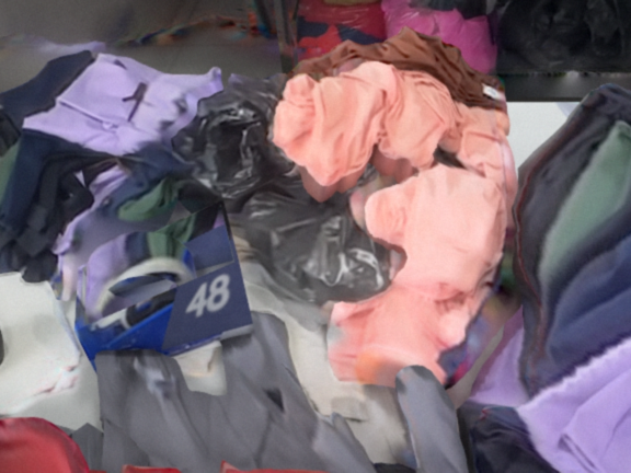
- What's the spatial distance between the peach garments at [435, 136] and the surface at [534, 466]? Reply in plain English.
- approx 32.2 centimetres
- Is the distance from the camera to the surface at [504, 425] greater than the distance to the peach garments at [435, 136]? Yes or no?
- No.
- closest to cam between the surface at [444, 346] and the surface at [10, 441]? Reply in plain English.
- The surface at [10, 441], it seems.
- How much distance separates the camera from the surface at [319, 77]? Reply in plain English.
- Approximately 75.0 centimetres.
